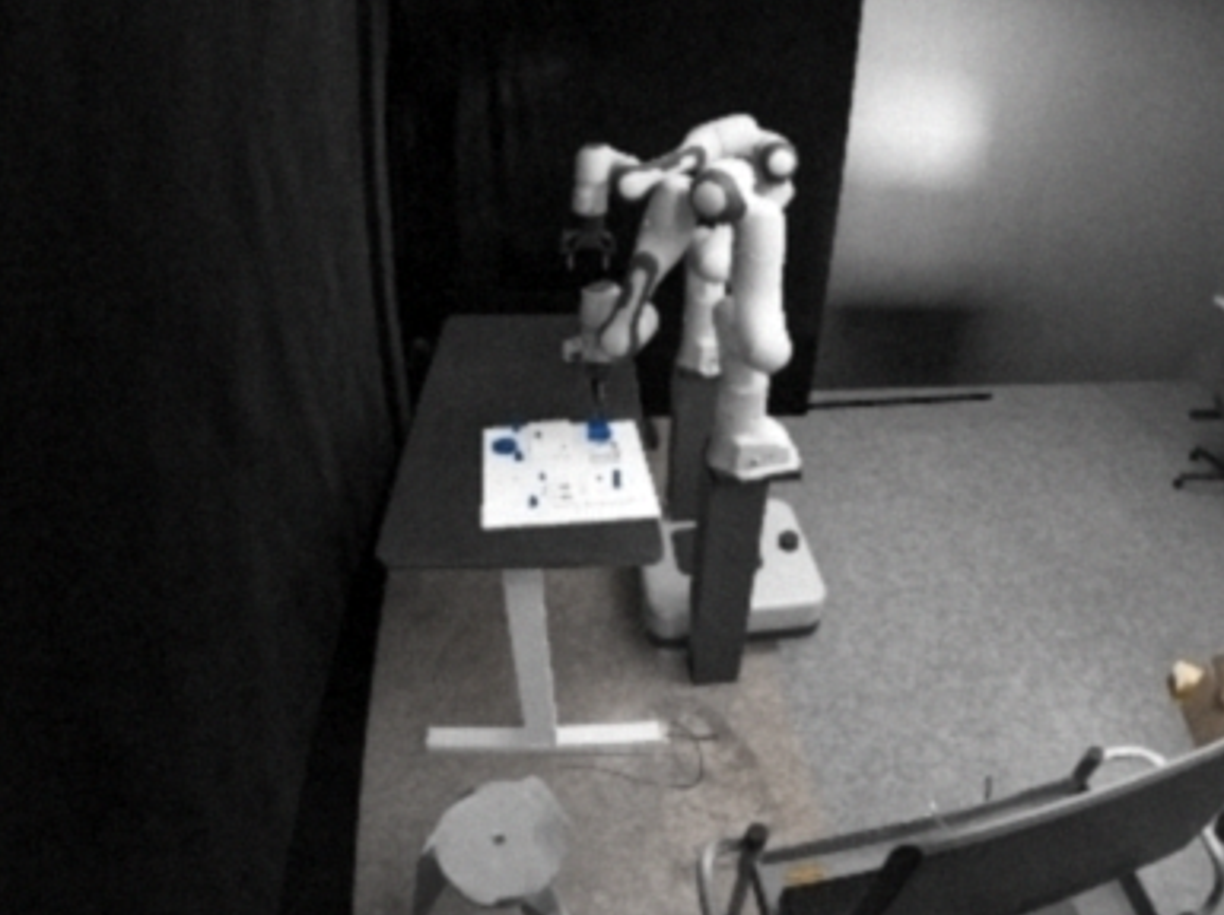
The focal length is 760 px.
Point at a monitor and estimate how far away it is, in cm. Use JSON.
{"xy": [914, 884], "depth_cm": 60.9}
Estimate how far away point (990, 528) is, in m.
2.878
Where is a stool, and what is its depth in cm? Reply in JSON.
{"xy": [538, 833], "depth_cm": 123.3}
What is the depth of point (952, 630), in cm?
238.0
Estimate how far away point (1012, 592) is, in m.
2.553
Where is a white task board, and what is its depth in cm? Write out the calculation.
Position in the image: (580, 487)
Edges: (484, 477), (645, 467)
Span in the image = √((645 − 484)² + (477 − 467)²) = 161 px
Physical span ≈ 37.5 cm
Depth = focal length × physical span ÷ span in the image = 760 × 37.5 ÷ 161 = 177.0 cm
